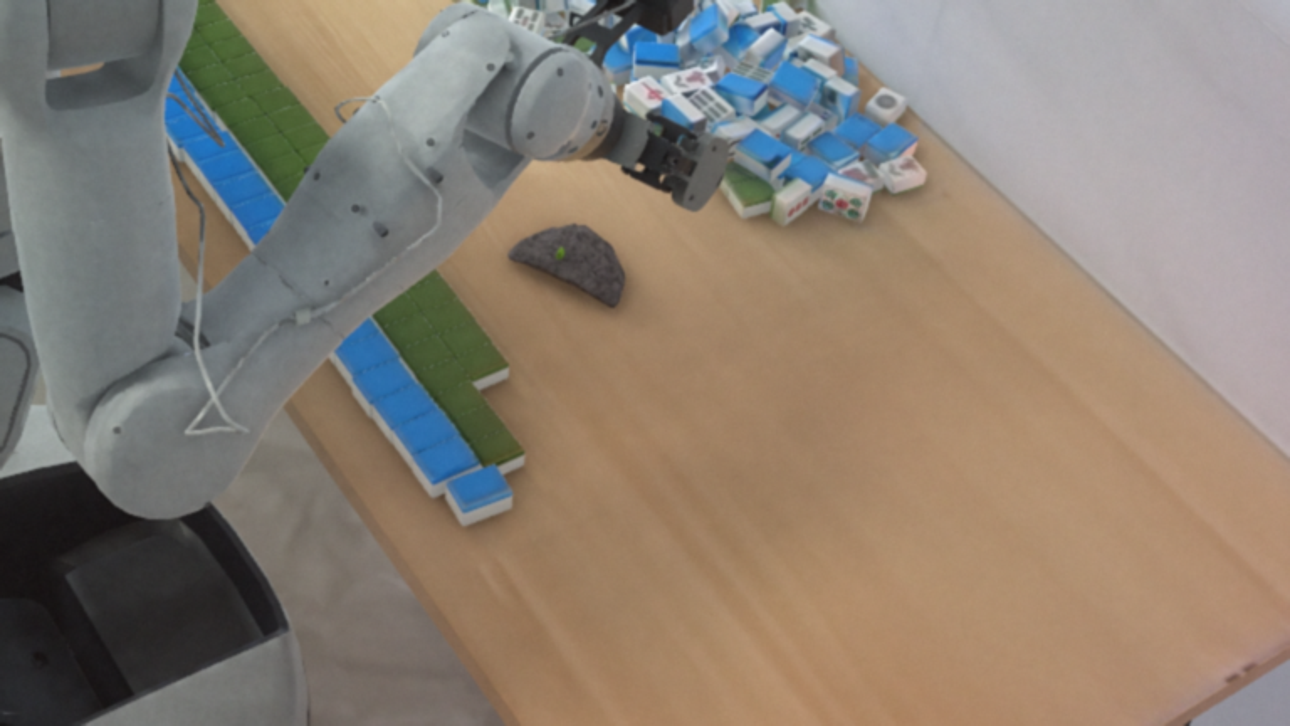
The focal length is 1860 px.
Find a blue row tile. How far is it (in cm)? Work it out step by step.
Position in the image: (462, 493)
Edge pixels: (450, 505), (508, 484)
Size in pixels = sqrt((508 - 450)**2 + (505 - 484)**2) = 62 px
Real size ~ 4.7 cm
Distance from the camera = focal length * real size / size in pixels = 1860 * 4.7 / 62 = 141.0 cm
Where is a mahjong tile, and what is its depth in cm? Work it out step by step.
Position in the image: (837, 199)
Edge pixels: (821, 188), (868, 204)
Size in pixels = sqrt((868 - 821)**2 + (204 - 188)**2) = 50 px
Real size ~ 4.5 cm
Distance from the camera = focal length * real size / size in pixels = 1860 * 4.5 / 50 = 167.4 cm
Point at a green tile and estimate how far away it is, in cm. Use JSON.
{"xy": [422, 330], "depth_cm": 153.6}
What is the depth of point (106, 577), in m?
1.957
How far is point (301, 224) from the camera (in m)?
1.161
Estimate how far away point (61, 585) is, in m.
1.967
